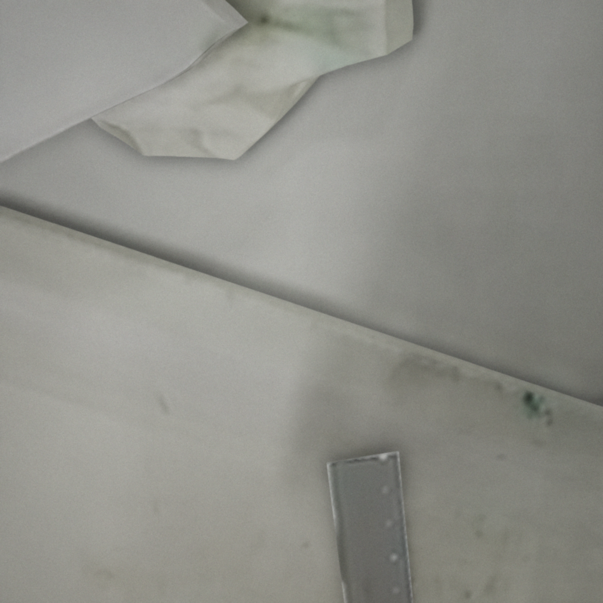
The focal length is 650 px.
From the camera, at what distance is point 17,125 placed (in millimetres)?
84

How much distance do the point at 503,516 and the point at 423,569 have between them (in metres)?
0.020

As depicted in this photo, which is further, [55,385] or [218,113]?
[55,385]

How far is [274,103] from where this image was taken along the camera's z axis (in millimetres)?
110

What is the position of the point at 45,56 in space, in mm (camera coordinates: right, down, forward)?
(-32, -30, 81)

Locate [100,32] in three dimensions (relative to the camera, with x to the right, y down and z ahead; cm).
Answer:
(-2.5, -3.3, 8.1)

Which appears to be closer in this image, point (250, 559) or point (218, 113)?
point (218, 113)

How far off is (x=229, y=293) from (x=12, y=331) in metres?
0.043

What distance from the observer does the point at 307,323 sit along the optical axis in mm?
127

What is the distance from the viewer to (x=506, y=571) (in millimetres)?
140

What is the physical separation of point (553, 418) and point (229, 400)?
0.215 ft

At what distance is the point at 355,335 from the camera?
0.420 ft

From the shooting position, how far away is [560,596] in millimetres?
142

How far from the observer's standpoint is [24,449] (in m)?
0.132

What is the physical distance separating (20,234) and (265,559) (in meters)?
0.082

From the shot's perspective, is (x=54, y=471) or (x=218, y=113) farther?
(x=54, y=471)

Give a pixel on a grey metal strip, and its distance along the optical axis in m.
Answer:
(380, 548), 0.137 m

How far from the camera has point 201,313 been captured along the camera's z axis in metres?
0.126
